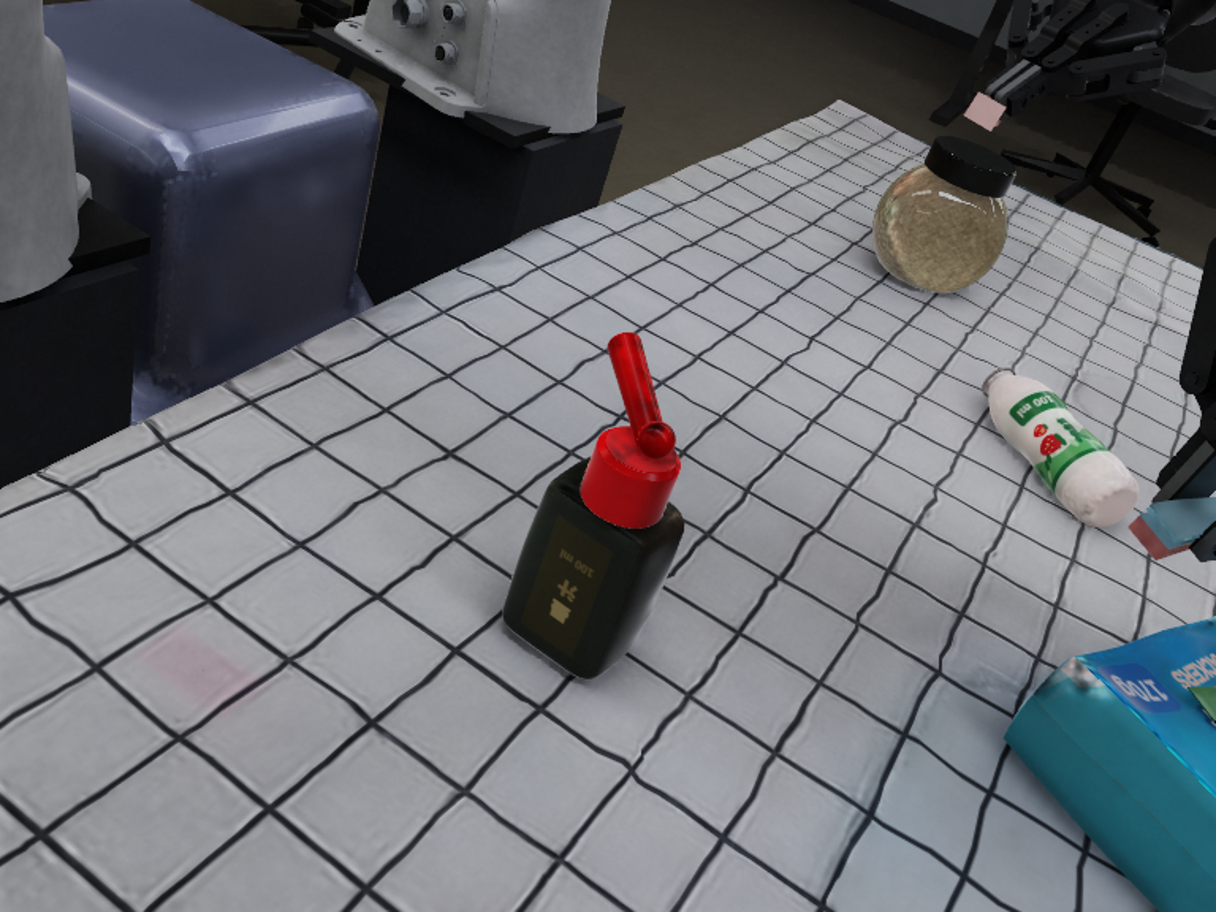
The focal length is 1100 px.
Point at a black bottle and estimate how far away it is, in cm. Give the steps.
Location: (592, 602)
Edge pixels: (525, 538), (655, 602)
Span in pixels = √((655 − 525)² + (602 − 538)²) = 145 px
True span ≈ 5.3 cm
Depth = focal length × true span ÷ span in pixels = 1100 × 5.3 ÷ 145 = 40.2 cm
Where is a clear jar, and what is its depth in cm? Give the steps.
Location: (919, 252)
Edge pixels: (877, 206), (997, 259)
Span in pixels = √((997 − 877)² + (259 − 206)²) = 131 px
True span ≈ 9.5 cm
Depth = focal length × true span ÷ span in pixels = 1100 × 9.5 ÷ 131 = 79.8 cm
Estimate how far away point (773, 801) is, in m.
0.39
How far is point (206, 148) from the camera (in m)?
0.63
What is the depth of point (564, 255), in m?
0.69
